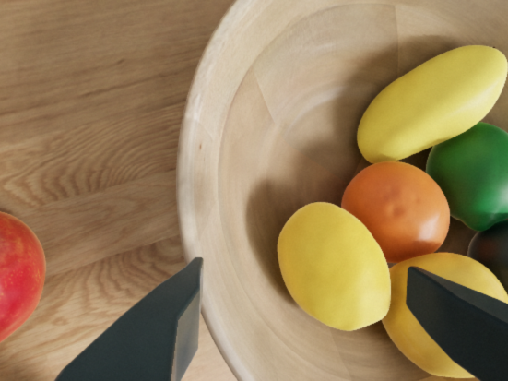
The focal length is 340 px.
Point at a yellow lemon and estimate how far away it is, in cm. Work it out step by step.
Pixel: (339, 271)
Opposite edges: (288, 290), (378, 244)
Size in the image = sqrt((378 - 288)^2 + (290 - 244)^2) = 101 px
Actual size: about 6.4 cm
Distance from the camera = focal length * actual size / size in the image = 340 * 6.4 / 101 = 21.5 cm
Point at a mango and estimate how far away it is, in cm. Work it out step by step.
Pixel: (443, 82)
Opposite edges: (413, 69), (451, 137)
Size in the image = sqrt((451 - 413)^2 + (137 - 69)^2) = 78 px
Actual size: about 6.0 cm
Distance from the camera = focal length * actual size / size in the image = 340 * 6.0 / 78 = 26.2 cm
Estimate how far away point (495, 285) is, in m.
0.20
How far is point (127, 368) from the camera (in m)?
0.07
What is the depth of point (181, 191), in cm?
16.2
